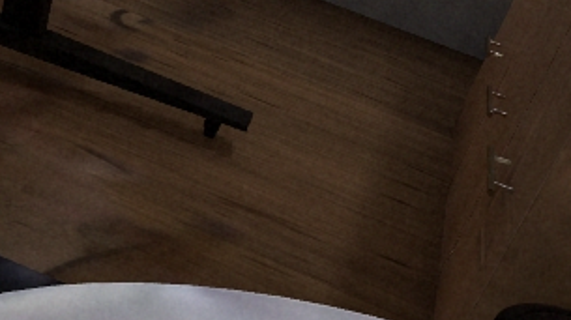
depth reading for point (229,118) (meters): 1.54
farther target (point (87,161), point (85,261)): point (87,161)
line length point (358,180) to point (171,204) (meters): 0.49
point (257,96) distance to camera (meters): 1.92
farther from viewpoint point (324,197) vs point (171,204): point (324,197)
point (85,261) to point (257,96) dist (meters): 0.90
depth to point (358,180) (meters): 1.68
